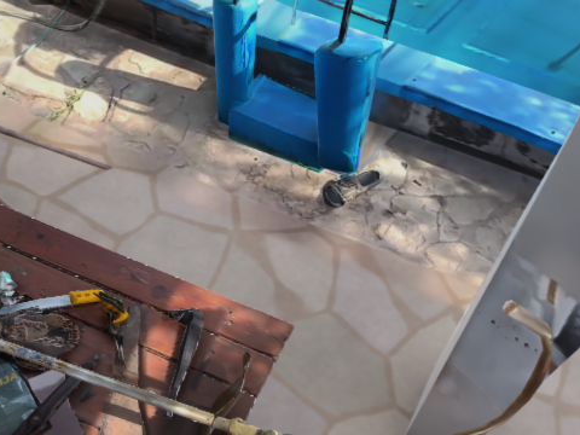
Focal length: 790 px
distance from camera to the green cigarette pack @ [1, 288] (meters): 1.91
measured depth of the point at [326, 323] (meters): 2.92
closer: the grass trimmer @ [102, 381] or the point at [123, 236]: grass trimmer @ [102, 381]
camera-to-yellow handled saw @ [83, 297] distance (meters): 1.94
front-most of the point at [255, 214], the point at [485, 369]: point at [485, 369]
